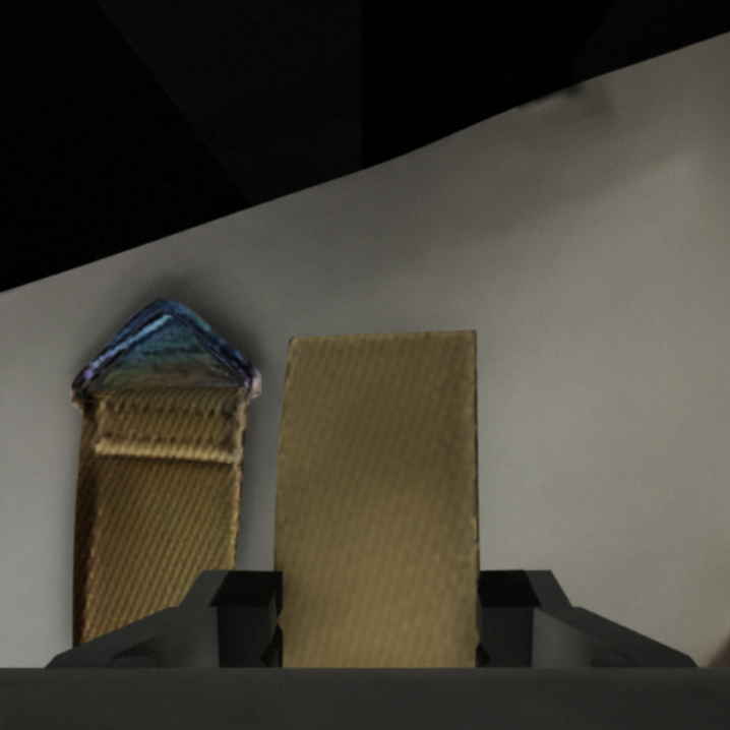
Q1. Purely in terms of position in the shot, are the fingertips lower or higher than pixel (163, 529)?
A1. lower

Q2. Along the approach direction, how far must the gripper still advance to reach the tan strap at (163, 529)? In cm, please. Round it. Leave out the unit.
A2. 4

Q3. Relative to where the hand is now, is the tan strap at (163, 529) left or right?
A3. left

